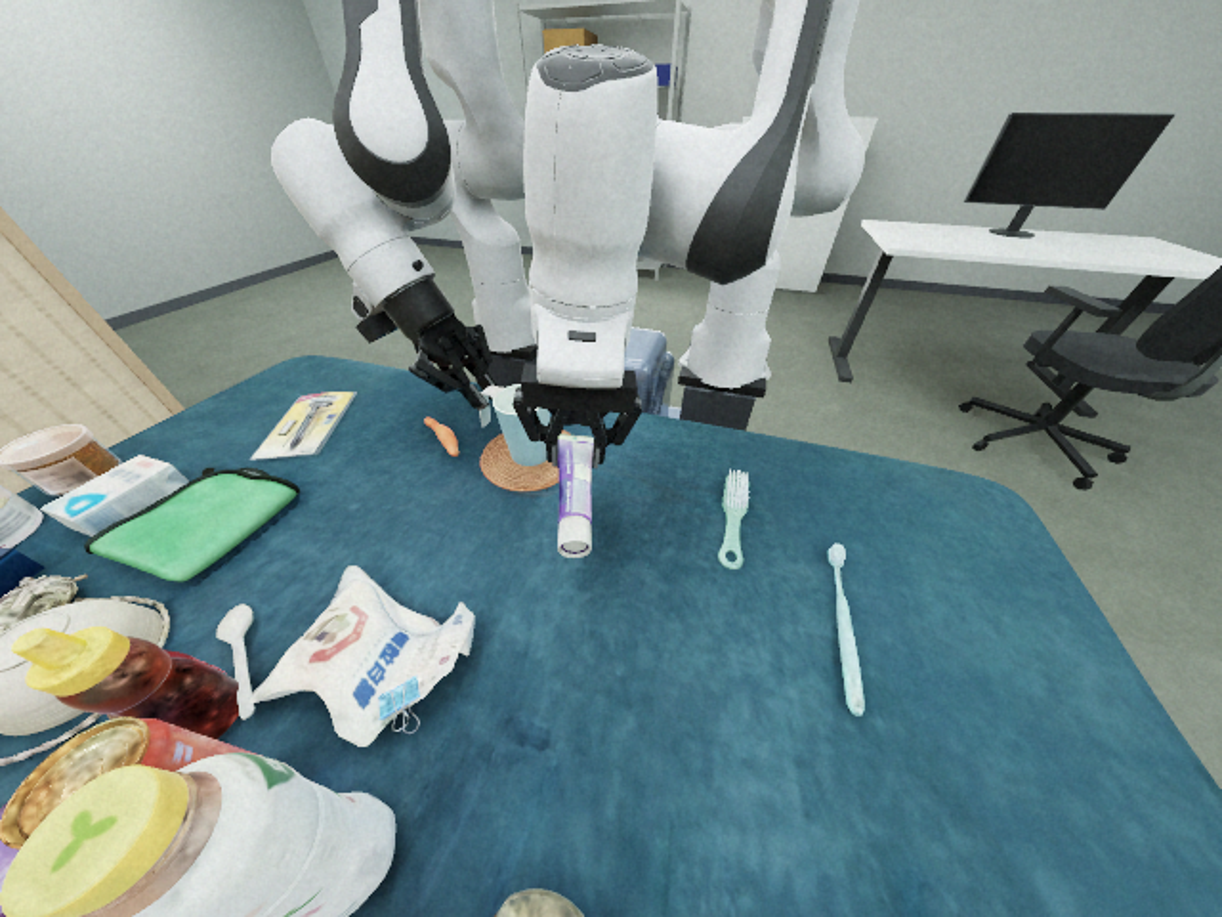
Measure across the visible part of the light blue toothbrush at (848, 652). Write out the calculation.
Real size ≈ 18.3 cm
Endpoints: (835, 544), (857, 716)
Size in the image = √((857 - 835)² + (716 - 544)²) = 173 px
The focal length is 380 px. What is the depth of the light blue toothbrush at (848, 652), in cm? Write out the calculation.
Depth = focal length · real size / size in the image = 380 · 18.3 / 173 = 40.2 cm
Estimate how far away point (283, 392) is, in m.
0.743
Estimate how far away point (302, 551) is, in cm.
47.5
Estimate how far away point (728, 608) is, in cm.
42.3
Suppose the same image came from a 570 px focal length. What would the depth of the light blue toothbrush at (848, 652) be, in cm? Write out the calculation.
Depth = focal length · real size / size in the image = 570 · 18.3 / 173 = 60.3 cm
